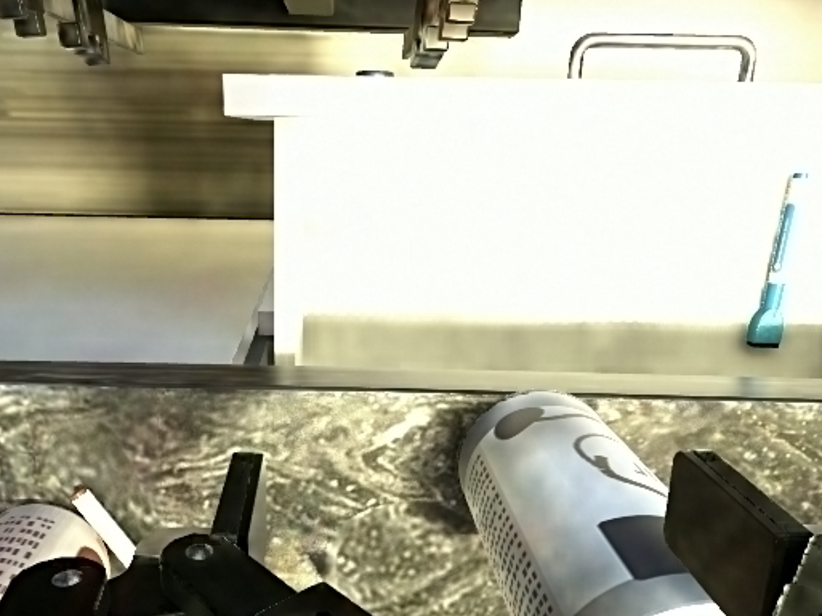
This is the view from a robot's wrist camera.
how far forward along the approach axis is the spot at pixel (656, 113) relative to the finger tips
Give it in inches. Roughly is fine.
Approximately 9 inches.

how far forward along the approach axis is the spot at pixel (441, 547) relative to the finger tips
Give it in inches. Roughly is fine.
Approximately 7 inches.

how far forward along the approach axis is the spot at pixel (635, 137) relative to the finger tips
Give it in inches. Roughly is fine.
Approximately 15 inches.

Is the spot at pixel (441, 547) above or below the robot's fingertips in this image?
Below.

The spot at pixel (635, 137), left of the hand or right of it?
Right.

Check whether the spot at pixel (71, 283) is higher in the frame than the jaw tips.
Yes.

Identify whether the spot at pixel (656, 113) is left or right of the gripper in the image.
Right.

